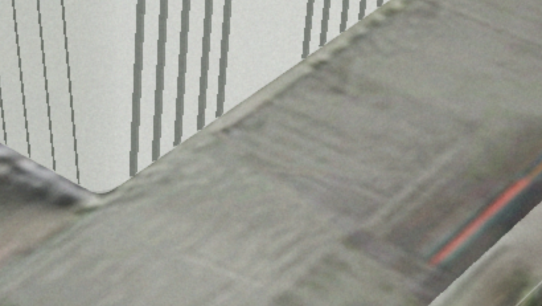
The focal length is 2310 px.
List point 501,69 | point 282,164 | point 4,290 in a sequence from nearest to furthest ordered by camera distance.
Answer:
point 4,290
point 282,164
point 501,69

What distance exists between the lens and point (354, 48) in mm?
2433

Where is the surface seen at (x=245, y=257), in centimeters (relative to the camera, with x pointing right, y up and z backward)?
(-2.4, -9.7, -214.7)

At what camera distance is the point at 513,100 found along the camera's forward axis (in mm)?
2366

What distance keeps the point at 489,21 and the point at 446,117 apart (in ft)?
0.61

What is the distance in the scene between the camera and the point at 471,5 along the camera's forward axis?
2.51 meters

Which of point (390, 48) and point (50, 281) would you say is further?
point (390, 48)

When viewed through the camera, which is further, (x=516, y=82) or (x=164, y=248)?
(x=516, y=82)

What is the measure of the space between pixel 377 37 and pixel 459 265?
1.257ft

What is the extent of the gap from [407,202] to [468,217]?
0.06 metres

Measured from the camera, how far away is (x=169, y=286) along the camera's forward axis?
211.0 cm

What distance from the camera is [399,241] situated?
7.131ft

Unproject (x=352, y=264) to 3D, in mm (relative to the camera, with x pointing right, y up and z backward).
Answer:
(75, -103, -2144)

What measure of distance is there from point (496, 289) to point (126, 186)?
41.2 cm

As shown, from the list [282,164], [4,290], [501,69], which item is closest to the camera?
[4,290]

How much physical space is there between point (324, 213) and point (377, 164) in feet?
0.32

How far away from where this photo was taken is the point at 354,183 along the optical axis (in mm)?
2244

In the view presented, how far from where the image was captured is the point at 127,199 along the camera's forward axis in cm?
221.2

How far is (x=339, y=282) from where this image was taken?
6.962 ft

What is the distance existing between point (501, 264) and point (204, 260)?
0.29 meters

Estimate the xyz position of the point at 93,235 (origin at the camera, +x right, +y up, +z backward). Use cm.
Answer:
(-16.7, -7.7, -216.7)

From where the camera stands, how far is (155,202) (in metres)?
2.21

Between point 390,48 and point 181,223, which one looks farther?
point 390,48
